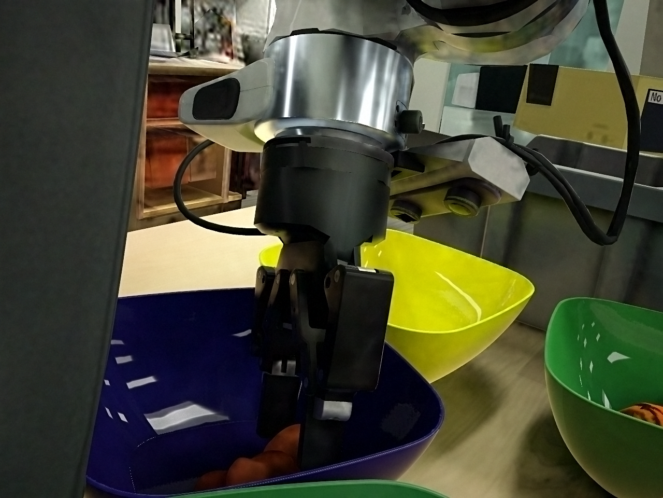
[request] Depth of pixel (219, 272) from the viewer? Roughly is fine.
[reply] 70 cm
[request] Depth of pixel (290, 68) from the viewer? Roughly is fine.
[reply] 33 cm
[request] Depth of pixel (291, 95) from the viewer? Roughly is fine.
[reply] 33 cm
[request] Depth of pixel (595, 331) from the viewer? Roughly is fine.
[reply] 52 cm
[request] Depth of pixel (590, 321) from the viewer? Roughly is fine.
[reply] 52 cm
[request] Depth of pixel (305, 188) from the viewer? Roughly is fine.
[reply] 33 cm
